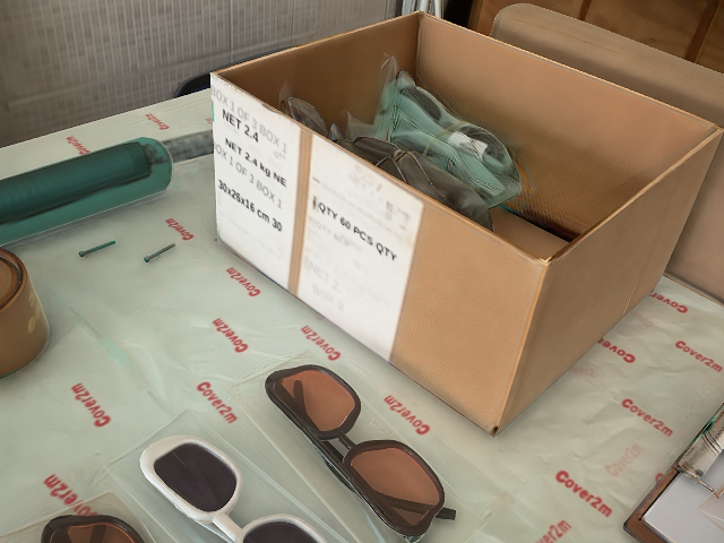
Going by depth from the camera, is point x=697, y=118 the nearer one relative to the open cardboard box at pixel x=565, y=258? no
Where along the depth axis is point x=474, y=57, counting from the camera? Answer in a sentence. In this image, the depth of point x=474, y=57 is roughly 68.2 cm.
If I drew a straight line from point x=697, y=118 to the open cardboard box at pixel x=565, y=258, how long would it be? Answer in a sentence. The open cardboard box at pixel x=565, y=258 lies at a distance from point x=697, y=118 of about 23.4 cm.
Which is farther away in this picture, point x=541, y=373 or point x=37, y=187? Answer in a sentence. Between point x=541, y=373 and point x=37, y=187, the one lying at greater depth is point x=37, y=187.
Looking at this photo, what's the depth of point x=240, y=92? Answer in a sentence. The camera is separated from point x=240, y=92 by 53.3 cm.
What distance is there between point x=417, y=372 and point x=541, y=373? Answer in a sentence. distance from point x=417, y=372 to point x=541, y=373 is roughly 8.7 cm
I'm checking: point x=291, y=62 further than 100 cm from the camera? no
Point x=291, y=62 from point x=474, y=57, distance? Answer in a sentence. The 3D distance between point x=291, y=62 and point x=474, y=57 comes to 18.4 cm.
